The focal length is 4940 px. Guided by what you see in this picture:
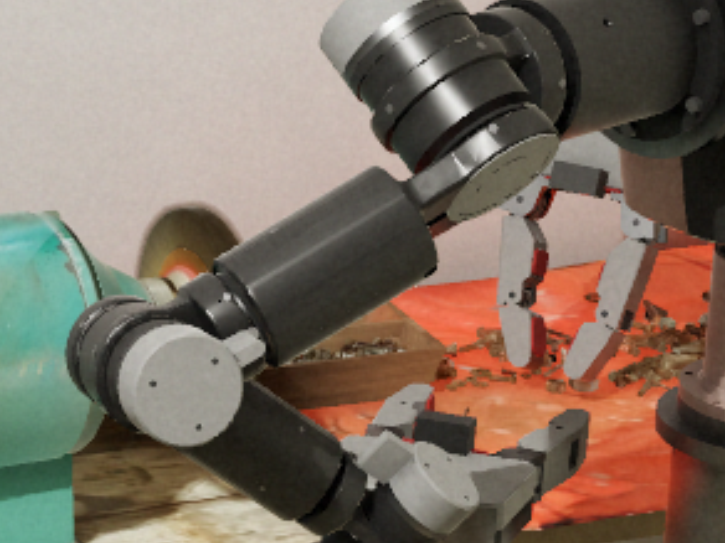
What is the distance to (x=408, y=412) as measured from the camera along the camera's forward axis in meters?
3.648

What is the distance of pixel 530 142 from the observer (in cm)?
318.9

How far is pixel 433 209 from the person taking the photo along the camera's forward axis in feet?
10.446

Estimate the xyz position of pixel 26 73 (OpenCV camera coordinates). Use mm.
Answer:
(-271, -160, 3988)

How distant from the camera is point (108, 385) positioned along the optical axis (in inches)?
123.46

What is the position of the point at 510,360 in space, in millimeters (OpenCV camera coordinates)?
(119, 72, 3965)

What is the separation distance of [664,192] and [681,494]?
254 mm

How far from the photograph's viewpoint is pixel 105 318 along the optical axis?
10.396 feet

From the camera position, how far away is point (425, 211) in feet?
10.430

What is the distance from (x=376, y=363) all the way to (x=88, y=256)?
450mm

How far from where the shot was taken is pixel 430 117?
319.1cm

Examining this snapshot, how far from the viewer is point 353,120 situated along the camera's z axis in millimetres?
4151

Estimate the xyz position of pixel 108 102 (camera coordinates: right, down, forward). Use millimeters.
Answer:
(-207, -138, 4033)

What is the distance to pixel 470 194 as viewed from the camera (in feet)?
10.520

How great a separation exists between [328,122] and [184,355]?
106.8cm
